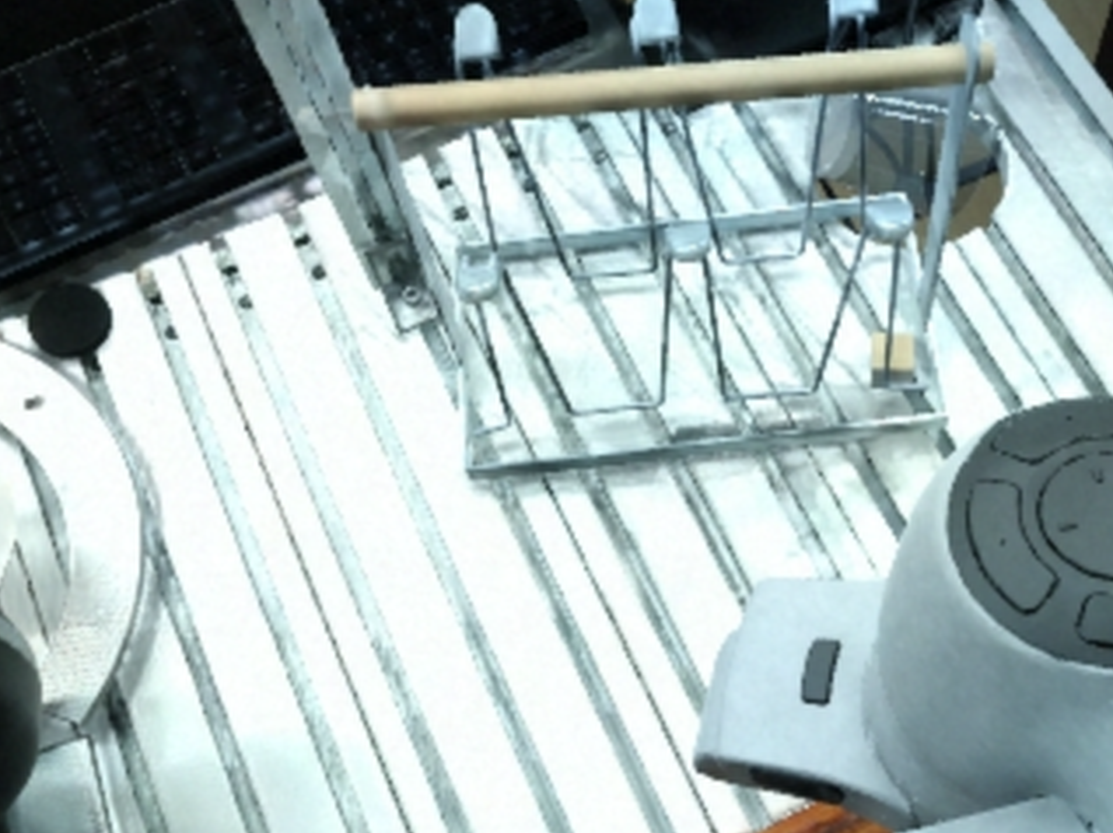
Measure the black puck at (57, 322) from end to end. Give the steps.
True size ≈ 4.2 cm
Edge pixels: (28, 322), (111, 322)
Size in the image = 111 - 28 = 83 px
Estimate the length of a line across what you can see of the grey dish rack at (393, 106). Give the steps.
True size ≈ 23.7 cm
Edge pixels: (413, 250), (954, 189)
Size in the image = sqrt((954 - 413)^2 + (250 - 189)^2) = 544 px
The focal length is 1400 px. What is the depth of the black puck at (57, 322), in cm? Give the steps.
Distance from the camera = focal length * true size / size in the image = 1400 * 4.2 / 83 = 70.8 cm
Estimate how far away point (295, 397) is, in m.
0.69
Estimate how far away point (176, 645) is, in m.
0.65
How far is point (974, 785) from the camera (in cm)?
34.9
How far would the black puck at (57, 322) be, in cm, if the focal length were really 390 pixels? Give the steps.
Distance from the camera = focal length * true size / size in the image = 390 * 4.2 / 83 = 19.7 cm
